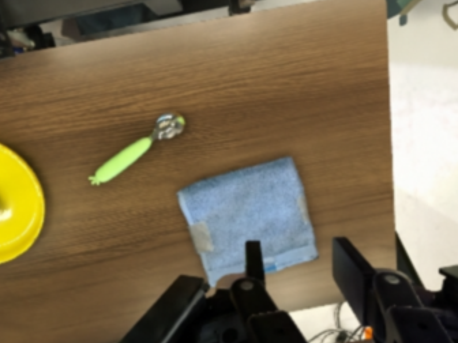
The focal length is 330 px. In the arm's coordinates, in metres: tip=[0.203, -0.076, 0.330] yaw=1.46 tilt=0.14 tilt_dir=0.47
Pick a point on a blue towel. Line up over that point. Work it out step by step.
Blue towel: at (278, 215)
Where the gripper would land: (238, 132)
Error right in the image ≈ 0.051 m
Error up in the image ≈ -0.122 m
Image right, in the arm's axes = (cos(yaw), sin(yaw)) = (cos(1.46), sin(1.46)) = (0.111, 0.994)
Image up, in the arm's axes = (-sin(yaw), cos(yaw)) = (-0.994, 0.111)
Move = error right × image right + error up × image up = 0.051 × (0.111, 0.994) + (-0.122) × (-0.994, 0.111) = (0.127, 0.037) m
Target = tip + move = (0.203, -0.076) + (0.127, 0.037) = (0.330, -0.039) m
Length of the move = √(0.127² + 0.037²) = 0.132 m
Lined up before moving (within 0.02 m)? 0.132 ≥ 0.02, so no
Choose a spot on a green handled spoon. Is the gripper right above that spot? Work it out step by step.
Green handled spoon: at (166, 124)
Where the gripper would land: (238, 132)
Error right in the image ≈ -0.093 m
Error up in the image ≈ 0.018 m
Image right, in the arm's axes = (cos(yaw), sin(yaw)) = (cos(1.46), sin(1.46)) = (0.111, 0.994)
Image up, in the arm's axes = (-sin(yaw), cos(yaw)) = (-0.994, 0.111)
Move = error right × image right + error up × image up = -0.093 × (0.111, 0.994) + 0.018 × (-0.994, 0.111) = (-0.028, -0.090) m
Target = tip + move = (0.203, -0.076) + (-0.028, -0.090) = (0.175, -0.166) m
Length of the move = √((-0.028)² + (-0.090)²) = 0.094 m
Lined up (within 0.02 m)? 0.094 ≥ 0.02, so no
